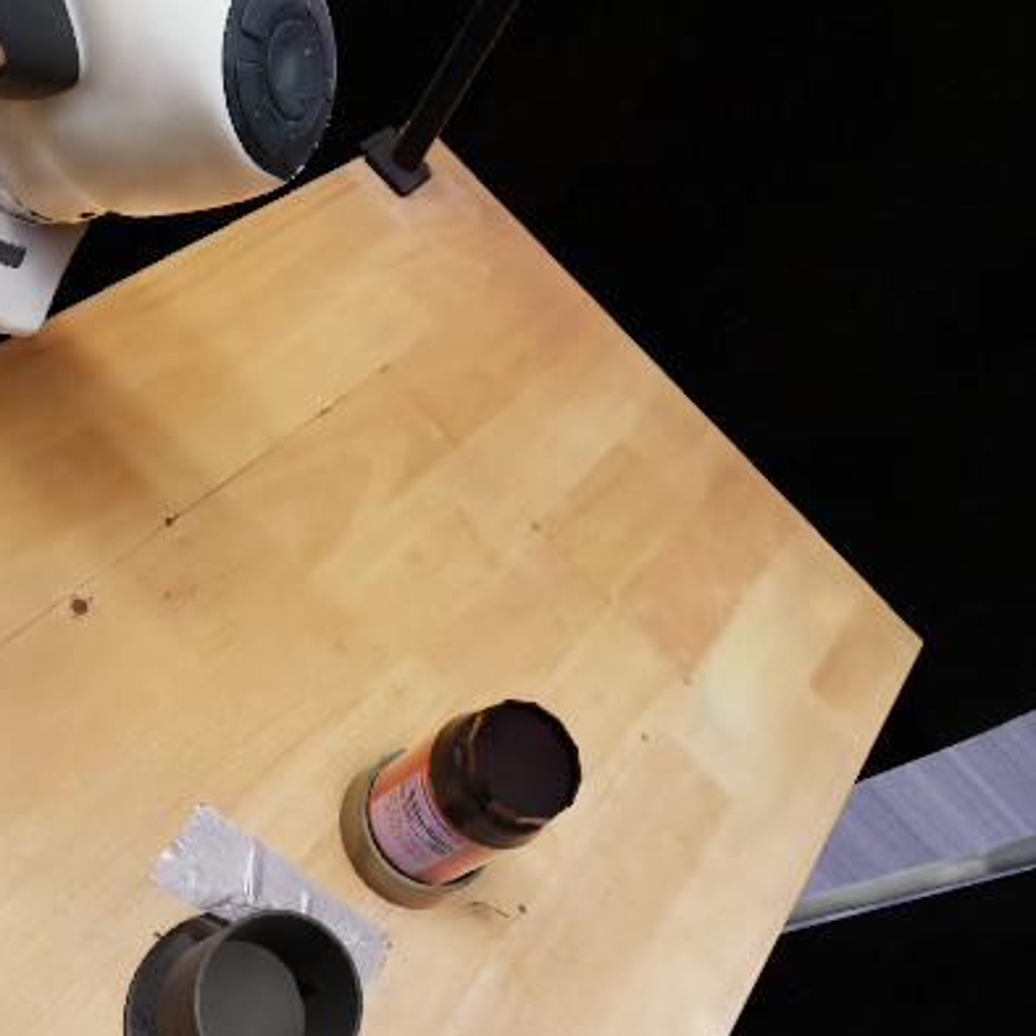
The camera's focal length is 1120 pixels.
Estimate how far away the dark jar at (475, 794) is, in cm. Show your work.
True size ≈ 6.8 cm
Opposite edges: (434, 732), (512, 850)
Size in the image = sqrt((512 - 434)^2 + (850 - 732)^2) = 141 px
Distance = focal length * true size / size in the image = 1120 * 6.8 / 141 = 54.0 cm
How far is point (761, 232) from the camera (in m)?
0.85
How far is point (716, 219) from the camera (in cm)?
86.3
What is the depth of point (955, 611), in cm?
96.8
